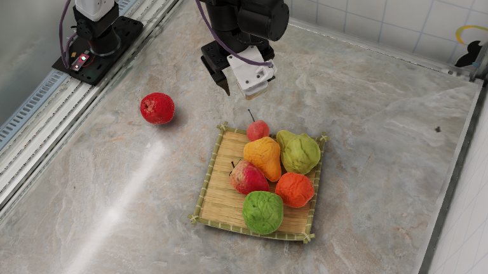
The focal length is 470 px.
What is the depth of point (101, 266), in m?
0.82
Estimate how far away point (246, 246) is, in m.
0.82
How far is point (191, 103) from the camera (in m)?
1.00
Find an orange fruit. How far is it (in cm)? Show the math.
Pixel: (259, 150)
Opposite edges: (250, 142), (280, 168)
Apparent size = sqrt((280 - 250)^2 + (168 - 142)^2) = 40 px
True size: about 7.3 cm
Depth = focal length * true size / apparent size = 470 * 7.3 / 40 = 85.8 cm
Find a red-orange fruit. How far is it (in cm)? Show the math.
Pixel: (286, 188)
Opposite edges: (281, 176), (307, 202)
Apparent size = sqrt((307 - 281)^2 + (202 - 176)^2) = 37 px
True size: about 6.3 cm
Depth = focal length * true size / apparent size = 470 * 6.3 / 37 = 80.0 cm
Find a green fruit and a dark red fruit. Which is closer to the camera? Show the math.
Green fruit: pixel (260, 210), depth: about 76.8 cm
Dark red fruit: pixel (158, 104), depth: about 92.3 cm
Comparison: 76.8 < 92.3
Closer: green fruit
